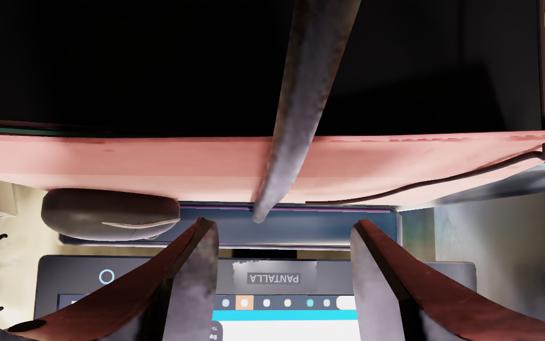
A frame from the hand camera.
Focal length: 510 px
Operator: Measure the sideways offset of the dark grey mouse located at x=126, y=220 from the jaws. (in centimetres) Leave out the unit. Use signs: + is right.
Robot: -9.7
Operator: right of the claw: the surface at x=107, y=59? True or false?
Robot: false
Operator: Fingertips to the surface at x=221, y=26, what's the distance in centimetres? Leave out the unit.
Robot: 9.9
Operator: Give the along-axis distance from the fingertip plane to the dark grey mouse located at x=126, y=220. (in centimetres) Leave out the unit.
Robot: 10.4
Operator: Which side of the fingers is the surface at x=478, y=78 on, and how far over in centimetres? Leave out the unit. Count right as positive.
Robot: 9.0
